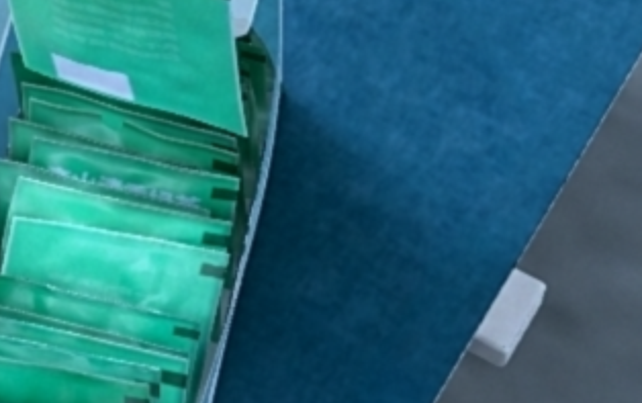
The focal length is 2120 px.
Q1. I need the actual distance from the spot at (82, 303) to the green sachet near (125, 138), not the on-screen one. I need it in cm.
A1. About 6.7 cm apart.

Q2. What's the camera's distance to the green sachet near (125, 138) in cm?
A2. I'd estimate 80.6 cm.

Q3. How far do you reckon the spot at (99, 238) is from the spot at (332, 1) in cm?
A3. About 18.6 cm, straight-line.

